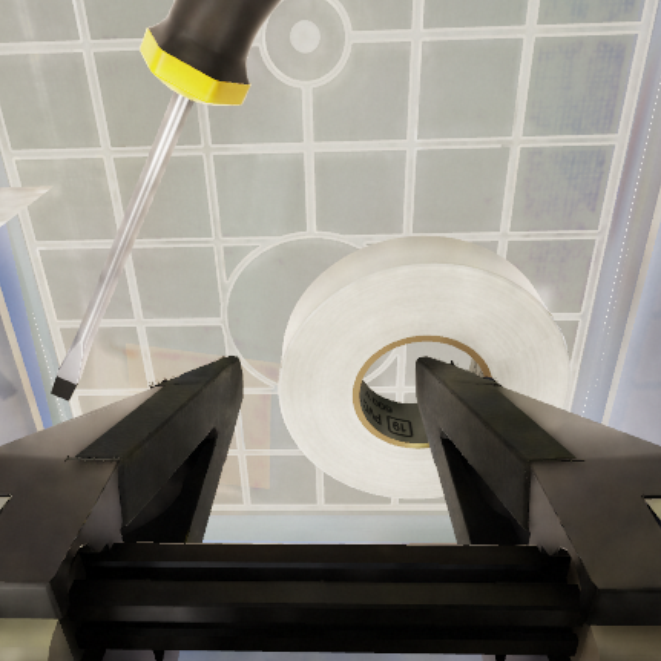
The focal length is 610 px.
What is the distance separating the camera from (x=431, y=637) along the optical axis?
0.268 ft

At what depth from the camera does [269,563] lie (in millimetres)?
84

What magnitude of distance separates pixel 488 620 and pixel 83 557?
55 millimetres

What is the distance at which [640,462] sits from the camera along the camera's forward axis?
0.284ft

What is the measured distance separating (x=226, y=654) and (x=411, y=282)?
11.7 cm

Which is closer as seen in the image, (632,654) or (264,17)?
(632,654)

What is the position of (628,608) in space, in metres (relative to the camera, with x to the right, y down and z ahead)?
(0.034, 0.031, 0.071)

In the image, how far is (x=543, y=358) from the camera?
5.92 inches

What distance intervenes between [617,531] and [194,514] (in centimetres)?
8.0

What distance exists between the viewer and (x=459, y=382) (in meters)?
0.132

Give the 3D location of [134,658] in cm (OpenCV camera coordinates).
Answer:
(-3.1, 5.2, 9.7)

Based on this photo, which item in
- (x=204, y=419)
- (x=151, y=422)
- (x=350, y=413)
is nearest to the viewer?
(x=151, y=422)

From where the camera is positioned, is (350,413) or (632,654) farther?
(350,413)

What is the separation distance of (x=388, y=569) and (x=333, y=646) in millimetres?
12

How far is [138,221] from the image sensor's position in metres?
0.141

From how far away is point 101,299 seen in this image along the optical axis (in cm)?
15.3

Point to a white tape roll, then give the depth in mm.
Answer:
(330, 321), 145 mm

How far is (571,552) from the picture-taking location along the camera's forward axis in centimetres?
7.5
